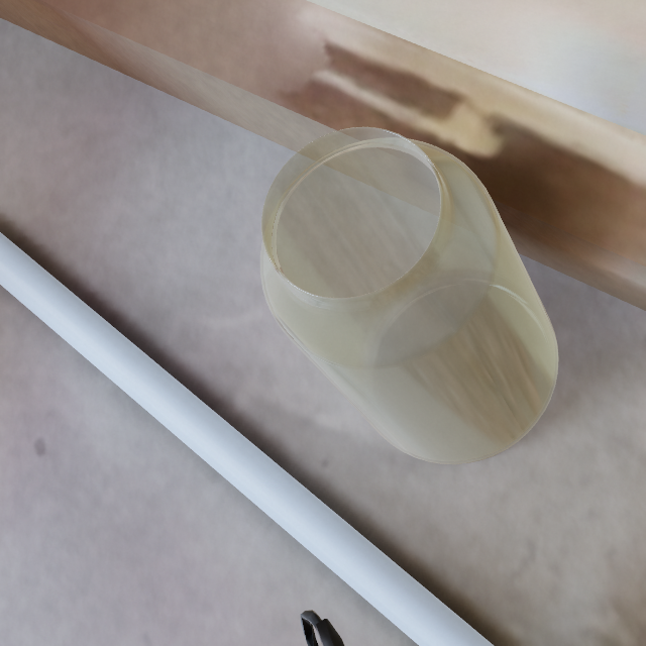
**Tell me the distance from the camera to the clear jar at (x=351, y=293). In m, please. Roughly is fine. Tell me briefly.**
0.90 m, roughly.

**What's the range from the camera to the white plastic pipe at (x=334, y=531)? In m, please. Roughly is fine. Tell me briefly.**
I'd estimate 0.89 m.

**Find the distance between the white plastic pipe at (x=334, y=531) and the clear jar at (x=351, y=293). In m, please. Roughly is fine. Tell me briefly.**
I'd say 0.14 m.

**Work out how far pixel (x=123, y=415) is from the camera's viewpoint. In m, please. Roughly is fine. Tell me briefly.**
0.99 m.

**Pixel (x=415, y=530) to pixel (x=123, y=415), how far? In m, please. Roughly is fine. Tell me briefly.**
Roughly 0.21 m.

